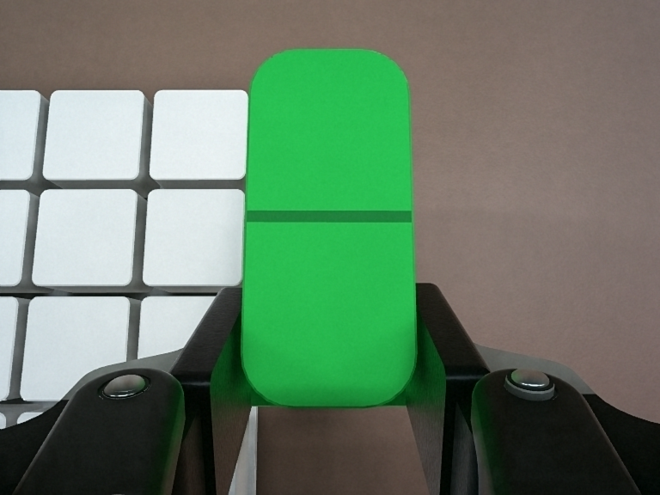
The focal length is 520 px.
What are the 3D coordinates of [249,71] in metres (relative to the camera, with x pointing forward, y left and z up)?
(0.190, 0.029, 0.064)

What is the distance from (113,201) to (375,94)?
98mm

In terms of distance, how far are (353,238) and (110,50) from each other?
0.15 metres

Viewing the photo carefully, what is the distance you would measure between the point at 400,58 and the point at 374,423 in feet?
0.42

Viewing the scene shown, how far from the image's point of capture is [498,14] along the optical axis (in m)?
0.20

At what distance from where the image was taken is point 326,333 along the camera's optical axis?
80 millimetres

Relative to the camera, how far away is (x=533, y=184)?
182 mm

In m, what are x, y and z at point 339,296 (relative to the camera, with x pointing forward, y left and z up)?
(0.081, -0.002, -0.008)

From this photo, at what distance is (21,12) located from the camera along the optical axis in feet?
0.63

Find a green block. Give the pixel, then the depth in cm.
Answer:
(301, 352), 7.9 cm

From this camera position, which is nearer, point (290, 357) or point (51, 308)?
point (290, 357)

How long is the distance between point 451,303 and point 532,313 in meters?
0.03

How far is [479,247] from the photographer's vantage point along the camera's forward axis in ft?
0.58

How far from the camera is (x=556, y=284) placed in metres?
0.18

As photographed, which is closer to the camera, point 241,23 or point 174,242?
point 174,242

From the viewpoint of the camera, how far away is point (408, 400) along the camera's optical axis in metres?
0.09

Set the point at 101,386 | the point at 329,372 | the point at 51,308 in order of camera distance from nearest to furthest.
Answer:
1. the point at 101,386
2. the point at 329,372
3. the point at 51,308

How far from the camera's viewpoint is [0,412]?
14.3 cm
